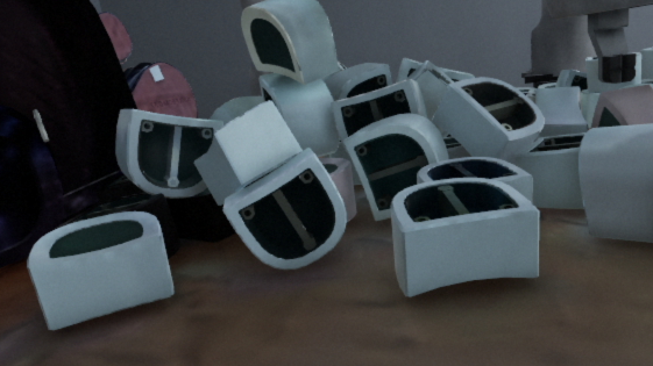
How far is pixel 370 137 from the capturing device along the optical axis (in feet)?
0.80

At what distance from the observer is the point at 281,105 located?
0.900ft

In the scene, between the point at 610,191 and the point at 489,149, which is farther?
the point at 489,149

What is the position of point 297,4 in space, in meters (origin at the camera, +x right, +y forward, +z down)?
(-0.015, 0.272, -0.094)

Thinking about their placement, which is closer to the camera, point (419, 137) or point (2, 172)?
point (419, 137)

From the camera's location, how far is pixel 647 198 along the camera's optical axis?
0.593 feet

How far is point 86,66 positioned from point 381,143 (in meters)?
0.23

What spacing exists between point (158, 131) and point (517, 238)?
0.18m

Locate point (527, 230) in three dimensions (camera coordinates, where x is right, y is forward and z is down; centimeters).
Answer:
(6.6, 16.2, 1.6)

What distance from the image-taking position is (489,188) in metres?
0.19

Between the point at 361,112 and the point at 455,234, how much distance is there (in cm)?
13.5

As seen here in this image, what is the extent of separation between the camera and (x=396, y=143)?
252 millimetres

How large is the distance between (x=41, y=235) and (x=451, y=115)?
0.24m

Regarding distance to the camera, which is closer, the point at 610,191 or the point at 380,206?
the point at 610,191

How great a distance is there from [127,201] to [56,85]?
0.12 meters

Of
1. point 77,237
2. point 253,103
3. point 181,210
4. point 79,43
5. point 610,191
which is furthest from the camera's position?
point 79,43

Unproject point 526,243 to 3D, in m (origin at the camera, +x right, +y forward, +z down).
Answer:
(0.067, 0.164, 0.020)

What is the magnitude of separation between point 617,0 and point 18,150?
35.4 centimetres

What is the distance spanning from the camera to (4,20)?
1.033 feet

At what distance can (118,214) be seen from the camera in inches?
8.92

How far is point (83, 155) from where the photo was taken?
0.35 m

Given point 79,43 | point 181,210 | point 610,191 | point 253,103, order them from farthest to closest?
point 79,43 → point 253,103 → point 181,210 → point 610,191

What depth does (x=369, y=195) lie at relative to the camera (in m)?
0.25
